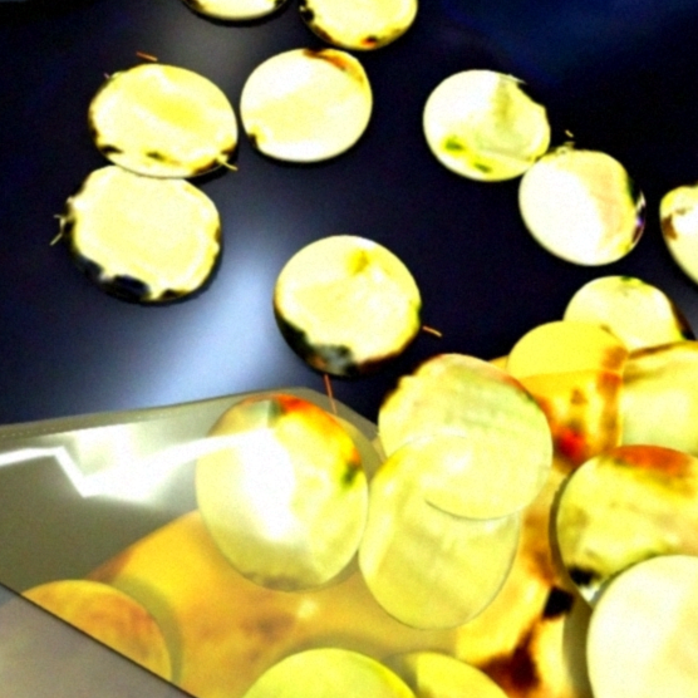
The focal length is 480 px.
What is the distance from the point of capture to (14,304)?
102 millimetres

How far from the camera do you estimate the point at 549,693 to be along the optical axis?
8.5 centimetres

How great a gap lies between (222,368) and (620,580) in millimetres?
81

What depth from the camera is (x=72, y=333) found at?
10.2 cm

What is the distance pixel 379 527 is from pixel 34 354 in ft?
0.260

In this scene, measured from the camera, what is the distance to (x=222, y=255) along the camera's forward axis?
0.110 meters

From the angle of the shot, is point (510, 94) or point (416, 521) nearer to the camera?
point (416, 521)

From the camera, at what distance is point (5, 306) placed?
10.1 centimetres

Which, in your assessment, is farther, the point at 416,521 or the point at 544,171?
the point at 544,171

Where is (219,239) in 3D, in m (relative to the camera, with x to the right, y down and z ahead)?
(-0.029, -0.025, 0.107)

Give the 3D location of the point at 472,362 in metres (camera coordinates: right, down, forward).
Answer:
(0.025, 0.003, 0.100)

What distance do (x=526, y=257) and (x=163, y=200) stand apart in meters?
0.087

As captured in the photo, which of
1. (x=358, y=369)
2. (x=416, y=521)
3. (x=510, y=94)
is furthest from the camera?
(x=510, y=94)

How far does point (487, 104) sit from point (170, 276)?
0.090 m

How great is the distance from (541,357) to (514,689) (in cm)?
6.1

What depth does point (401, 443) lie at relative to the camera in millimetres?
88

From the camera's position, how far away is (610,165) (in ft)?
0.403

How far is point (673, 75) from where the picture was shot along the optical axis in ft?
0.448

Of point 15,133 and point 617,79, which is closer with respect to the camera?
point 15,133

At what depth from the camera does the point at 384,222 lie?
11.6cm

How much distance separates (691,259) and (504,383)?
6.3cm

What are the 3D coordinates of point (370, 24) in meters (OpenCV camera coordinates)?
(0.006, -0.086, 0.125)

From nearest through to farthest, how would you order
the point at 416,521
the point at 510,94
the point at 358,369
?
the point at 416,521, the point at 358,369, the point at 510,94
